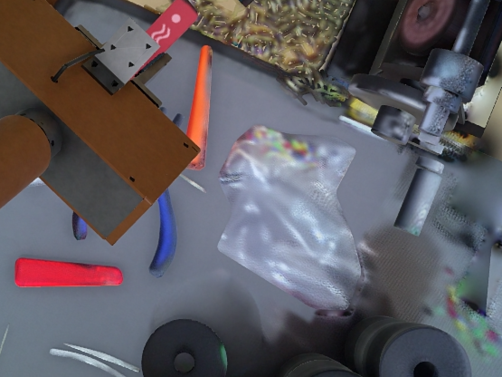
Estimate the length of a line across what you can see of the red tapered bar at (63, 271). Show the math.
Actual size ≈ 8.2 cm
Opposite edges: (14, 271), (121, 271)
Size in the image = 121 − 14 = 107 px
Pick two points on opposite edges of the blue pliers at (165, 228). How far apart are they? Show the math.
Actual size ≈ 6.1 cm
Opposite edges: (159, 277), (170, 198)
Size in the image = √((170 − 159)² + (277 − 198)²) = 80 px
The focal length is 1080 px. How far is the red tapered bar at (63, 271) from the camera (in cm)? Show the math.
Depth = focal length × actual size / size in the image = 1080 × 8.2 / 107 = 82.8 cm
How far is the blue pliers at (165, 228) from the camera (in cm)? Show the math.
Depth = focal length × actual size / size in the image = 1080 × 6.1 / 80 = 82.3 cm
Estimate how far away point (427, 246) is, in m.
0.835
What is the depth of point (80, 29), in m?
0.717
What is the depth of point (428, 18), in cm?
71.2
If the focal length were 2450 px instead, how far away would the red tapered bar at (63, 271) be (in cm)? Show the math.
Depth = focal length × actual size / size in the image = 2450 × 8.2 / 107 = 187.8 cm
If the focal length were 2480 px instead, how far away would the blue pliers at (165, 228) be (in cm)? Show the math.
Depth = focal length × actual size / size in the image = 2480 × 6.1 / 80 = 189.1 cm
